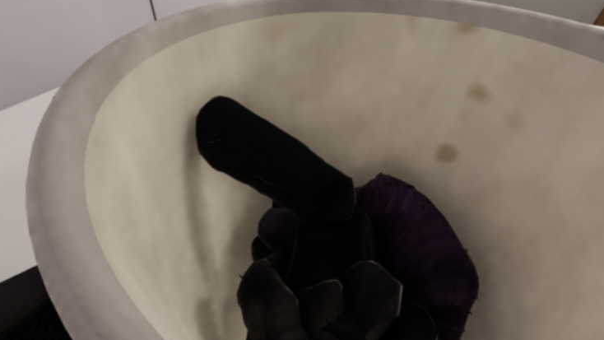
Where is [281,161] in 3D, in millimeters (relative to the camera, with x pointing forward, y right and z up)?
(58, -4, 1)

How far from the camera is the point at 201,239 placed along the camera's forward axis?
0.237 ft

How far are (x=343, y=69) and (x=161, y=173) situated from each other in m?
0.052

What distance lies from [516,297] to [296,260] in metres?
0.047

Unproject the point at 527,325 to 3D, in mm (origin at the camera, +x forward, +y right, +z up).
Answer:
(64, 43, -30)

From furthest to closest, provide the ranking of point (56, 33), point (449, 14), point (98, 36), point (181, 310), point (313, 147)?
point (98, 36), point (56, 33), point (313, 147), point (449, 14), point (181, 310)

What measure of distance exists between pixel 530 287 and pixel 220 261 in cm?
7.1

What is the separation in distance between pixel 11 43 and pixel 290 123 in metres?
0.283

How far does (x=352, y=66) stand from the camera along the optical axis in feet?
0.264

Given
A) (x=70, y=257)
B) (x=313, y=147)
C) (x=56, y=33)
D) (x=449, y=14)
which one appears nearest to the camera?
(x=70, y=257)

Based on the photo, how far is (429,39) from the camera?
74 millimetres

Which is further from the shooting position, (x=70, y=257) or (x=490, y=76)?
(x=490, y=76)

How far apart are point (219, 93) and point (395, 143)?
5.0 cm

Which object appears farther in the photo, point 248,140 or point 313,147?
point 313,147

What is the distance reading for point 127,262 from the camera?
29mm

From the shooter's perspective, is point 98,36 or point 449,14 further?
point 98,36

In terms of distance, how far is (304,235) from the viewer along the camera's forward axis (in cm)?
6.5

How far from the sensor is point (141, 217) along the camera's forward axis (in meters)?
0.043

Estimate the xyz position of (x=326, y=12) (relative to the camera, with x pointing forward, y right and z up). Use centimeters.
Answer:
(7.3, 0.5, 3.6)

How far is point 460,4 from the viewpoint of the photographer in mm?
69

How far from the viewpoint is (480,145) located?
7.6 cm

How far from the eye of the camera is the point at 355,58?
7.9 cm
